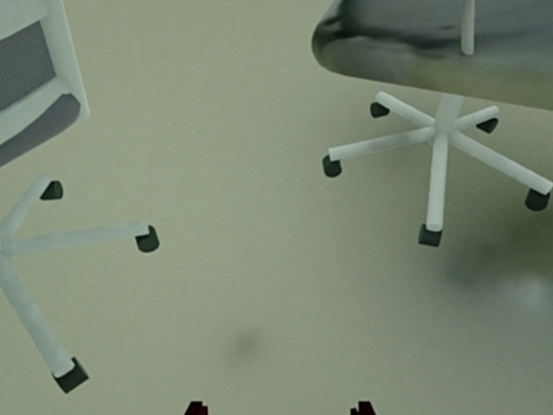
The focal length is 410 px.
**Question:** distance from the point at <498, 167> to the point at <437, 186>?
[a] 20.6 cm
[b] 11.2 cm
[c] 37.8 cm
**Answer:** a

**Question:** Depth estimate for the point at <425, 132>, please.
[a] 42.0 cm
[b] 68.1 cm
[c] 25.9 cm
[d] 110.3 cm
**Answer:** d

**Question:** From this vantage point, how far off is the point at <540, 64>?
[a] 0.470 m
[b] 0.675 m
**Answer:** b

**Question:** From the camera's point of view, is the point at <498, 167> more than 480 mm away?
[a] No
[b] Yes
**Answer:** b

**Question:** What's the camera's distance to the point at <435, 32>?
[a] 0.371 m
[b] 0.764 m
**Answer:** b

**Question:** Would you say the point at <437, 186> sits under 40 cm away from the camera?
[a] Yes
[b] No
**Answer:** b

